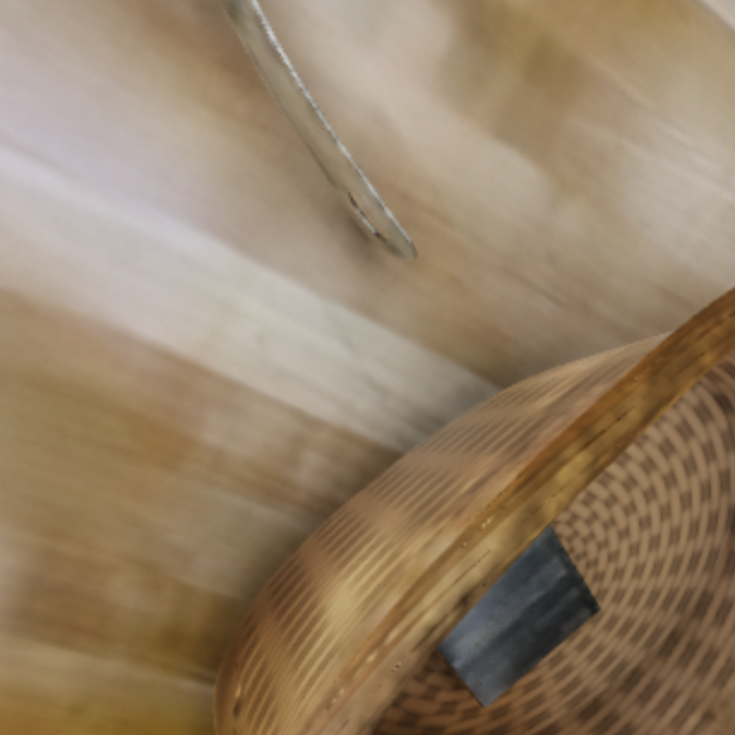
Tell me if the point at (118, 320) is beyond 0.3m from the camera. Write 1 for yes and 0 for no.
Answer:
0
Tell me if the point at (323, 587) is beyond 0.09m from the camera. Write 1 for yes and 0 for no.
Answer:
1
Tell me if the point at (462, 604) is beyond 0.07m from the camera. Write 1 for yes and 0 for no.
Answer:
1
Tell me if the point at (294, 18) is beyond 0.08m from the camera. Write 1 for yes and 0 for no.
Answer:
1
